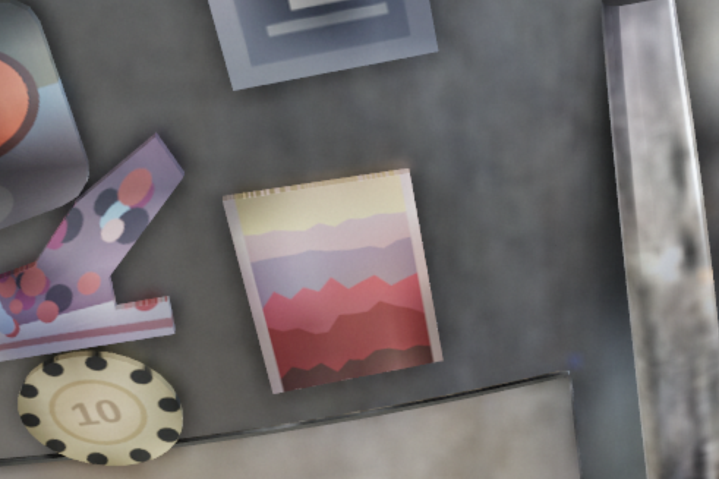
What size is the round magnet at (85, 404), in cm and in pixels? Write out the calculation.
True span ≈ 6.1 cm
Edges: (20, 388), (181, 428)
Apparent span = √((181 − 20)² + (428 − 388)²) = 166 px
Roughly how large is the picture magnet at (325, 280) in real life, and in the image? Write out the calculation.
True span ≈ 6.5 cm
Edges: (247, 295), (425, 262)
Apparent span = √((425 − 247)² + (295 − 262)²) = 181 px
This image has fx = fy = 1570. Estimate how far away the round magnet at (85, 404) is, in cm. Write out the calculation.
Distance = focal length × true span ÷ apparent span = 1570 × 6.1 ÷ 166 = 57.7 cm
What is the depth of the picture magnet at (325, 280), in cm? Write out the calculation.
Distance = focal length × true span ÷ apparent span = 1570 × 6.5 ÷ 181 = 56.4 cm
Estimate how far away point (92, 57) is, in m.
0.500
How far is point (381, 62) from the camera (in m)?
0.512
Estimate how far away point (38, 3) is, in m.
0.486
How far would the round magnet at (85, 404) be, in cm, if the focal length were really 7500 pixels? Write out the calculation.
Distance = focal length × true span ÷ apparent span = 7500 × 6.1 ÷ 166 = 275.6 cm
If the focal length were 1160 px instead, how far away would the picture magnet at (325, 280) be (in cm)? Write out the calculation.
Distance = focal length × true span ÷ apparent span = 1160 × 6.5 ÷ 181 = 41.7 cm
